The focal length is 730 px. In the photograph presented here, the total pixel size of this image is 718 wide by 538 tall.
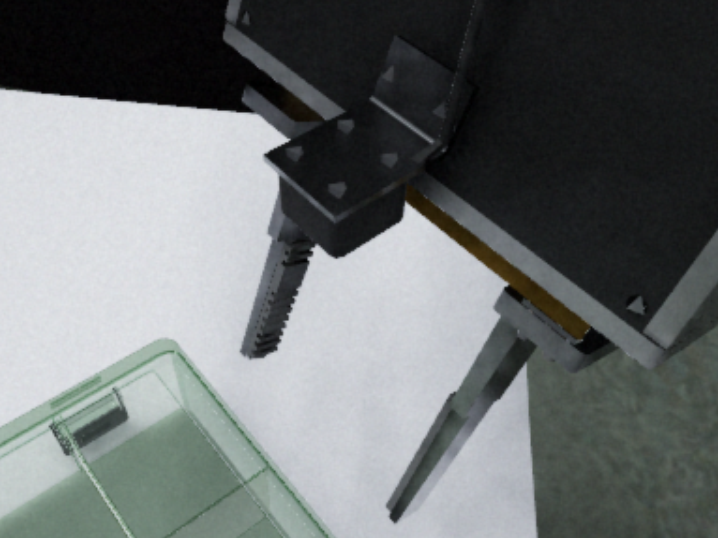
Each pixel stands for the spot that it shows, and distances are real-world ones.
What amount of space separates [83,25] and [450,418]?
117.6 cm

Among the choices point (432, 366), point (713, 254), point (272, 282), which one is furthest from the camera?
point (432, 366)

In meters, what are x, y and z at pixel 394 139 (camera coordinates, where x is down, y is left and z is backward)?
(-0.031, -0.009, -0.178)

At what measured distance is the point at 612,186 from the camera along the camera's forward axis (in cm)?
15.1

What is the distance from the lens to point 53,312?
33.6 centimetres

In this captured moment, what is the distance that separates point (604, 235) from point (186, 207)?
27.5 cm

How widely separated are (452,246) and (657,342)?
228 mm

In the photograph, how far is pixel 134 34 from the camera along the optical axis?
1.191m

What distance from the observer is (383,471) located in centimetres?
29.1

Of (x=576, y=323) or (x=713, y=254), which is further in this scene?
(x=576, y=323)

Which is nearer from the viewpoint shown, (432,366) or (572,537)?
(432,366)

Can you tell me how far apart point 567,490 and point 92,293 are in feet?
2.595

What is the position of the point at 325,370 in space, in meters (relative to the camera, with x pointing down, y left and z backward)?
(0.045, 0.015, -0.322)

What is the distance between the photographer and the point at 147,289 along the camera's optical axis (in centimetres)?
34.8

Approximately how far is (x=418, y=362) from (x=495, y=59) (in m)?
0.186

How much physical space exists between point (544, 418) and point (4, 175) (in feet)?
2.719

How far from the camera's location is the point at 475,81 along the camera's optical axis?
169mm

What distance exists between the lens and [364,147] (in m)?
0.176

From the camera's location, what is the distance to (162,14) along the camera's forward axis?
1156 millimetres

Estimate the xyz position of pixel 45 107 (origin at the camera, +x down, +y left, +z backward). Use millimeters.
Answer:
(-96, 188, -438)

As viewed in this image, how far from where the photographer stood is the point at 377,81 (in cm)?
18.6

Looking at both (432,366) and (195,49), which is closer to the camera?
(432,366)

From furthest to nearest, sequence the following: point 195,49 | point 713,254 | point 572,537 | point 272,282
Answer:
1. point 195,49
2. point 572,537
3. point 272,282
4. point 713,254
